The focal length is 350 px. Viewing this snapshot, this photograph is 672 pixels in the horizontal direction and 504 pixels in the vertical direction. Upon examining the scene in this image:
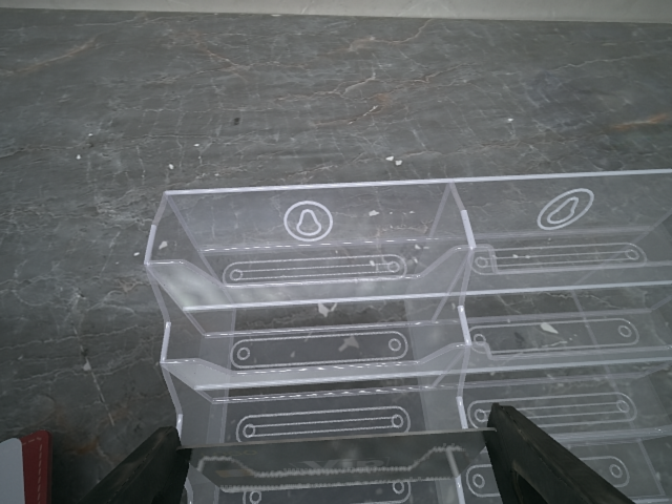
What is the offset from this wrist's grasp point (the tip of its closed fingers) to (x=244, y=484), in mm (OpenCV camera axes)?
(-32, 29, 26)

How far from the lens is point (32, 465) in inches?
5.79

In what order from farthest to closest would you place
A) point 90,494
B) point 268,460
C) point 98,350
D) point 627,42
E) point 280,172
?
1. point 627,42
2. point 280,172
3. point 98,350
4. point 268,460
5. point 90,494

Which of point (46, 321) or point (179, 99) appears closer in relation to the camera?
point (46, 321)

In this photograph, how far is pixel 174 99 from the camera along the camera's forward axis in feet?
0.978

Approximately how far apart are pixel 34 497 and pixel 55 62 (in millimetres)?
363

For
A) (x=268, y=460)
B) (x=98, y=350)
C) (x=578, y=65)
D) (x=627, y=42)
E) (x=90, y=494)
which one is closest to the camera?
(x=90, y=494)

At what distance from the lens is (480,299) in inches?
7.99

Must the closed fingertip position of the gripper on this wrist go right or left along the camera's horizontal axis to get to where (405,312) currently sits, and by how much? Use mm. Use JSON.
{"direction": "right", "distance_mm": 40}

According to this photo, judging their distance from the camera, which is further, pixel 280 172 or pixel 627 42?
pixel 627 42

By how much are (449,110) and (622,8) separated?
289 mm

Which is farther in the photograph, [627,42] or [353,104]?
[627,42]

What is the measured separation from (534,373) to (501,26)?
355mm

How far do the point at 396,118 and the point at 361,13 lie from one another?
201 millimetres

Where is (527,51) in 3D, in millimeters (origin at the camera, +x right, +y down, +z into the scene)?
(186, -194, 336)

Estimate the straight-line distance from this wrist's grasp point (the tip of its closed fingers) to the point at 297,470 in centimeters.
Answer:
2.8

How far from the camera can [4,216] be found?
23.4 cm

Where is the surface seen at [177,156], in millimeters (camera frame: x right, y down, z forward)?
(-120, -72, 263)

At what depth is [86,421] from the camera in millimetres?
170

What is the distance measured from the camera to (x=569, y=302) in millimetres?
202

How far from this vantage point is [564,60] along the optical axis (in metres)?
0.329

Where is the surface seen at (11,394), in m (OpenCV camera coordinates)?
(-0.165, 0.072, 0.176)

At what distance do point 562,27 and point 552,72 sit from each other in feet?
0.289

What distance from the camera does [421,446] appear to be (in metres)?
0.098

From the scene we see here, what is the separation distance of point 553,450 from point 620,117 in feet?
1.063

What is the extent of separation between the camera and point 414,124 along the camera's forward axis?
282mm

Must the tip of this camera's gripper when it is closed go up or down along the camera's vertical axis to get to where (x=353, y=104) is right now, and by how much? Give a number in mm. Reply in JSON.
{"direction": "up", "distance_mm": 177}
